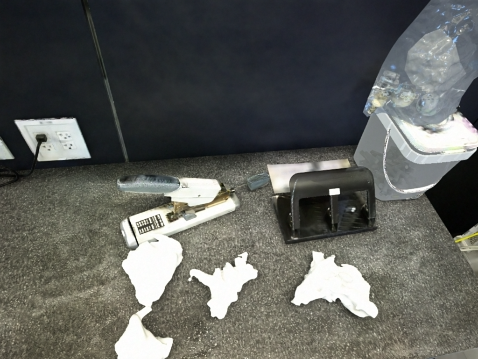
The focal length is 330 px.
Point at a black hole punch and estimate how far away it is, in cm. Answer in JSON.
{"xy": [318, 201], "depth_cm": 93.5}
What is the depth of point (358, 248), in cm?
87.6
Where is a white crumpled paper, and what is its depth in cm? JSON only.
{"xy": [321, 269], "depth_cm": 78.2}
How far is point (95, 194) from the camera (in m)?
0.902
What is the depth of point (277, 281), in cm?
80.0
